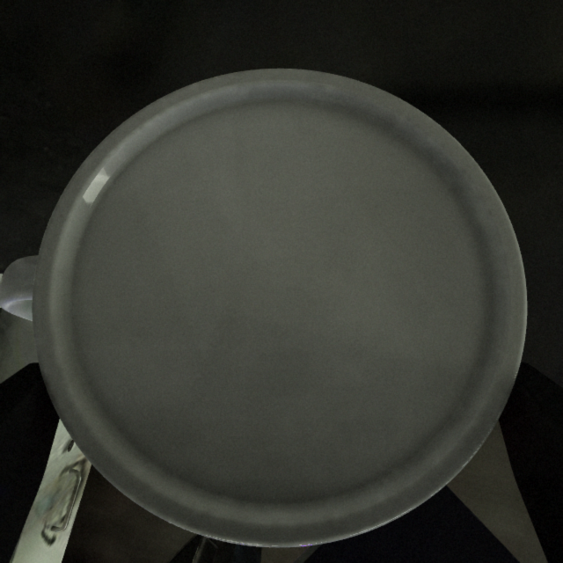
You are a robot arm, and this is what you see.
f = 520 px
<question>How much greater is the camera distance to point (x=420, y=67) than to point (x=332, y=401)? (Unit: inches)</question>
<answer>9.3 inches</answer>
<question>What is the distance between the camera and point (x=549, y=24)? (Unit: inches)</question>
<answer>13.1 inches</answer>
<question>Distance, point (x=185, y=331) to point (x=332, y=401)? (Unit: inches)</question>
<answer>1.2 inches</answer>
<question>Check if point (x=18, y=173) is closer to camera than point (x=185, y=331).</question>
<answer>no</answer>
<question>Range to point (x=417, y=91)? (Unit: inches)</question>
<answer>12.9 inches</answer>
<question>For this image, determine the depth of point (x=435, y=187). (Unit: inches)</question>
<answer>4.1 inches</answer>
